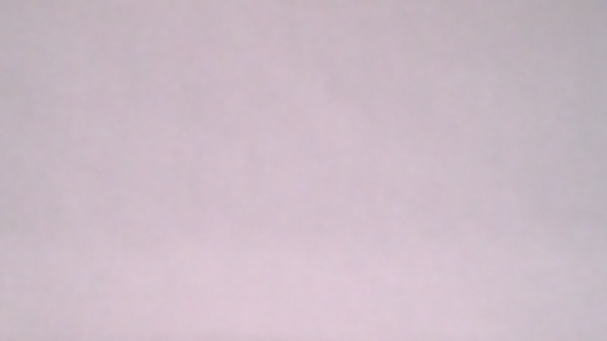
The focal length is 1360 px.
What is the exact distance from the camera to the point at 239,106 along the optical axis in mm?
257

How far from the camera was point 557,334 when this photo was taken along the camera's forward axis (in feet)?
0.894

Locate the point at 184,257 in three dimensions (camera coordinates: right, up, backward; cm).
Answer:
(-2.3, -1.7, -26.6)

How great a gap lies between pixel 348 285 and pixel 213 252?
0.027 m

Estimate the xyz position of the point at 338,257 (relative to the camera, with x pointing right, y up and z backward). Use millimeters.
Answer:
(7, -17, -267)

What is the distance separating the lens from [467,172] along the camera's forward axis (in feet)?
0.858

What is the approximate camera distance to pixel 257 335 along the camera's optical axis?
27.2 cm

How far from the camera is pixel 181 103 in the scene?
25.7 cm

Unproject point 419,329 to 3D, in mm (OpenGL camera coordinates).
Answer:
(23, -32, -272)

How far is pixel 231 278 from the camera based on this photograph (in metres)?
0.268

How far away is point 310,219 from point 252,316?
23mm

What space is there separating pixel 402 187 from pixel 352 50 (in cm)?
2.9

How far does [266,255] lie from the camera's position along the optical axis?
0.267m

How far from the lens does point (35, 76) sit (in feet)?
0.835

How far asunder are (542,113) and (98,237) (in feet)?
0.290

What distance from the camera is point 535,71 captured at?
25.6 cm

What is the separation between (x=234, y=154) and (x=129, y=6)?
1.35 inches

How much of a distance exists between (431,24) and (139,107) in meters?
0.056
